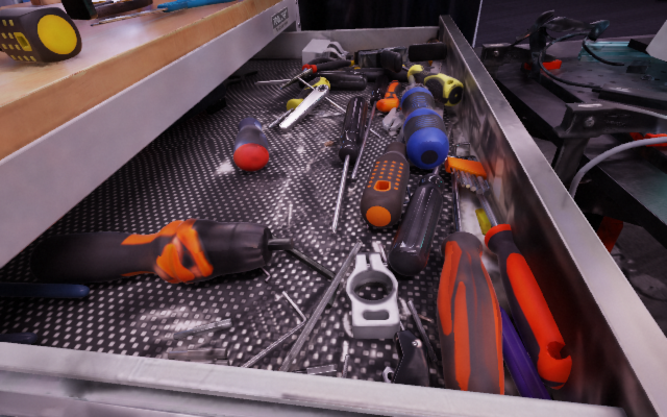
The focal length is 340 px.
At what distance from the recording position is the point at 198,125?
42.4 centimetres

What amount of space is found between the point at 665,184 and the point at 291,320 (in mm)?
314

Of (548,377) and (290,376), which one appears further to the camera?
(548,377)

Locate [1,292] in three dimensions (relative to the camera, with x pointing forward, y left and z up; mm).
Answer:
(218, 210, -53)

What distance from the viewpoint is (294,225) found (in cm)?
26.4

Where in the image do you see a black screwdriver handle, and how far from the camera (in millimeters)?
(405, 245), 205 millimeters

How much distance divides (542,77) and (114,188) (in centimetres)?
52.8

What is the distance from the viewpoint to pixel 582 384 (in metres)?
0.138

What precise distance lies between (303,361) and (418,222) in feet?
0.355

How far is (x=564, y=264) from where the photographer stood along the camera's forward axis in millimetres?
155

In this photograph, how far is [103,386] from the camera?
0.141 m

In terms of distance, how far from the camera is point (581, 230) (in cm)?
16.1

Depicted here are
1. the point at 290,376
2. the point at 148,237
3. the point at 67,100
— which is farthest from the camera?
the point at 148,237

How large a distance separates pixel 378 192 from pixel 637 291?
127.8 centimetres

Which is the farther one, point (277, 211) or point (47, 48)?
point (277, 211)

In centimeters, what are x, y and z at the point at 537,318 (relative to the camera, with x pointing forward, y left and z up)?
(16.6, -9.8, -5.3)

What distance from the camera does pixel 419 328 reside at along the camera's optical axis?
0.607 feet

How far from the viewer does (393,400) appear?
0.394 ft

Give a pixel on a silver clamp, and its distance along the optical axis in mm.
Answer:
(387, 315), 186 mm
